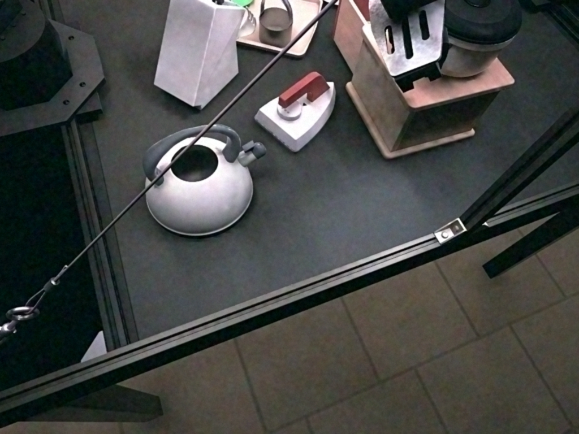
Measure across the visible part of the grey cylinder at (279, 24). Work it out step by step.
Real size ~ 5.2 cm
Opposite edges: (258, 24), (292, 24)
Size in the image = 292 - 258 = 34 px
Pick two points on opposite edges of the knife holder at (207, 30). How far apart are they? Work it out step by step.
Real size ~ 10.9 cm
Opposite edges: (161, 45), (237, 60)
Size in the image = sqrt((237 - 161)**2 + (60 - 45)**2) = 77 px
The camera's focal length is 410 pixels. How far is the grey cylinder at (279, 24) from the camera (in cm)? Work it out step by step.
Distance from the camera = focal length * real size / size in the image = 410 * 5.2 / 34 = 62.7 cm
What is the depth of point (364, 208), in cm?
54.0
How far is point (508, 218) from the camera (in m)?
0.53
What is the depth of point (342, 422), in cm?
110.9
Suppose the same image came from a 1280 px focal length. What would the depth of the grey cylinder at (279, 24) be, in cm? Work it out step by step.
Distance from the camera = focal length * real size / size in the image = 1280 * 5.2 / 34 = 195.8 cm
